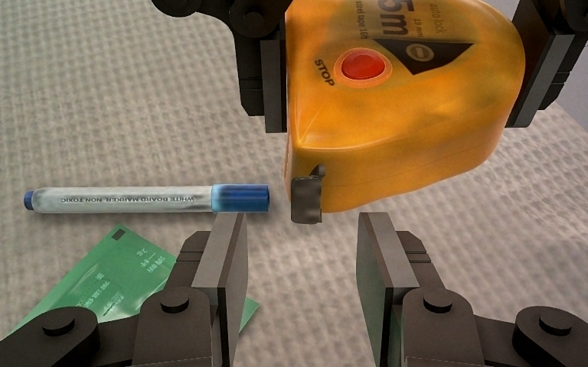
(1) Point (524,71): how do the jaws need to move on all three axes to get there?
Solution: Head 64 mm to the right, 40 mm up and 36 mm forward.
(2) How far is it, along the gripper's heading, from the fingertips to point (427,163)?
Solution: Point (427,163) is 13 mm ahead.
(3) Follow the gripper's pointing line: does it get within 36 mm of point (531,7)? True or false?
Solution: False.
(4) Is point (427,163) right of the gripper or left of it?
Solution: Right, judging by the image.
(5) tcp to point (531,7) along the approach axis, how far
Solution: Point (531,7): 37 mm.
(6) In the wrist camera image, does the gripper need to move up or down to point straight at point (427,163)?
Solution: Head up to aim at point (427,163).
